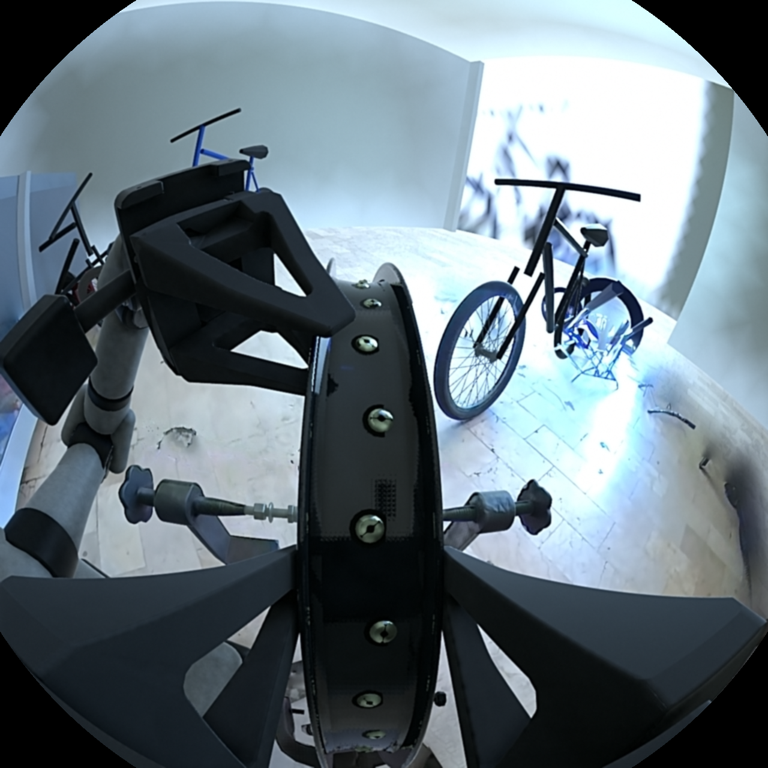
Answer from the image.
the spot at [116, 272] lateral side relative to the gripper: left
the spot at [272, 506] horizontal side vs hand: left
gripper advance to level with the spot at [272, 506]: 17.3cm
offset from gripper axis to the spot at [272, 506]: 9.6cm to the left, 6.6cm down
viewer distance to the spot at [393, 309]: 14.2cm
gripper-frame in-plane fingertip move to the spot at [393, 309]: 0.8cm to the right, 8.4cm up
